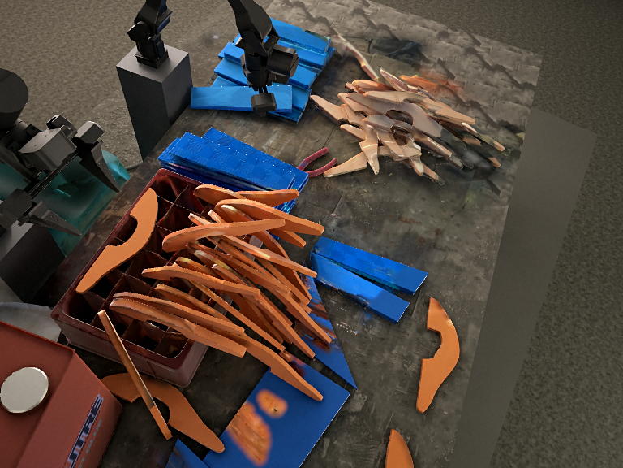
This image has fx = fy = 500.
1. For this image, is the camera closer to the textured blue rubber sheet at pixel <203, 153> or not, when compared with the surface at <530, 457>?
Yes
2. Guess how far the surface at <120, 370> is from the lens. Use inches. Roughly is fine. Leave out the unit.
41
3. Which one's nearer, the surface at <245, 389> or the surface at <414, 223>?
surface at <245, 389>
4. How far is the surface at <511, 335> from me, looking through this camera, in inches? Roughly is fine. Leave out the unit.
74
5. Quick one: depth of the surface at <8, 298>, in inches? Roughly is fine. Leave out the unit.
46
